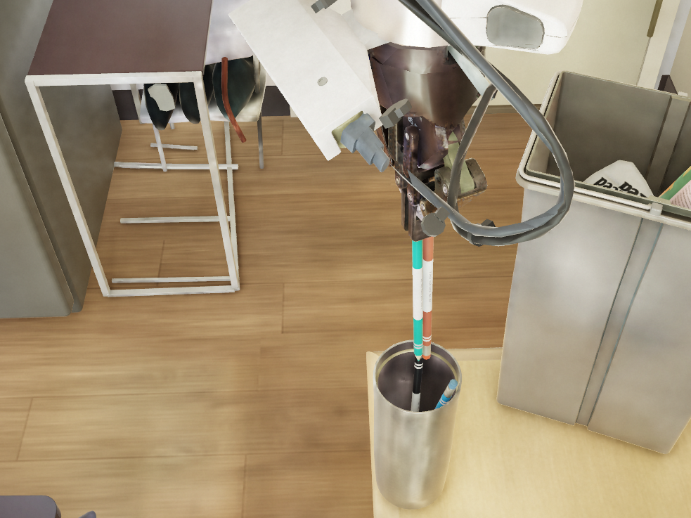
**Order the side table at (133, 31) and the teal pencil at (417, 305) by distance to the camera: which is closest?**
It looks like the teal pencil is nearer.

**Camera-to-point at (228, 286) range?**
2.11 m or so.

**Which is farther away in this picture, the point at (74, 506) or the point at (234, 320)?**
The point at (234, 320) is more distant.

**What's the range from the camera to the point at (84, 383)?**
About 1.95 m from the camera.

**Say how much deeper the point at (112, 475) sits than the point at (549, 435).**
Something like 0.84 m.

